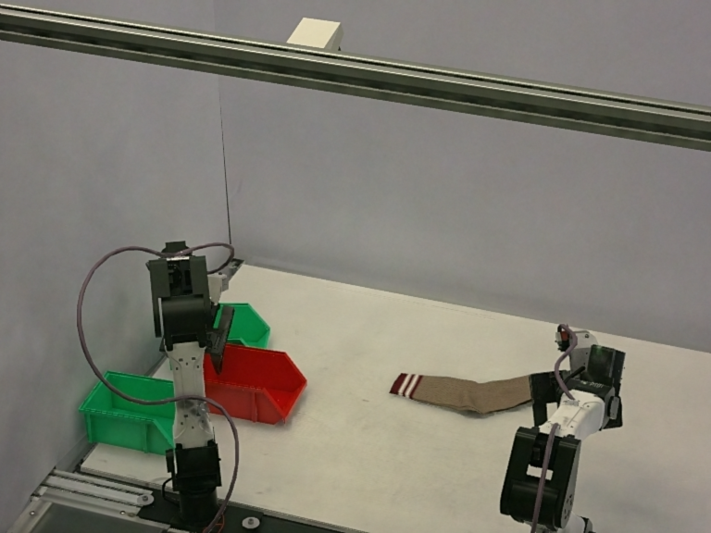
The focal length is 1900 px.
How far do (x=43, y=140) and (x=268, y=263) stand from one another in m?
0.883

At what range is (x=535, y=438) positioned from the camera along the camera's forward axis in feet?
8.737

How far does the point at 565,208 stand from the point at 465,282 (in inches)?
10.87

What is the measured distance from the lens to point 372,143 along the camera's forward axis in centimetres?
360.9

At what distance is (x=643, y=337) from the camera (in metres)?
3.611

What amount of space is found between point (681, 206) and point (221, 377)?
892 mm

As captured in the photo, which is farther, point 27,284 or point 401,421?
point 401,421

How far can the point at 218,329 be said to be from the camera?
3.352m

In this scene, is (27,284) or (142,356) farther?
(142,356)

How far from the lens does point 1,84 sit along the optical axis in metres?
2.887

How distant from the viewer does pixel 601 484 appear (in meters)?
3.204

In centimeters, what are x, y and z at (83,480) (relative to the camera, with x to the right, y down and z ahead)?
(-46.3, 36.5, 324.1)

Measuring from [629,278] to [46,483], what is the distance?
114.2 cm

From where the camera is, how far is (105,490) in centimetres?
321.3

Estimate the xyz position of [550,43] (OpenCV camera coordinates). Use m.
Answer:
(0.346, -0.395, 3.376)

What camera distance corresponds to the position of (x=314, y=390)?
345.2 cm

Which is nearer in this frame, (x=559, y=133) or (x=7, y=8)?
(x=7, y=8)

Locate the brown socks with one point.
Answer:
(430,390)
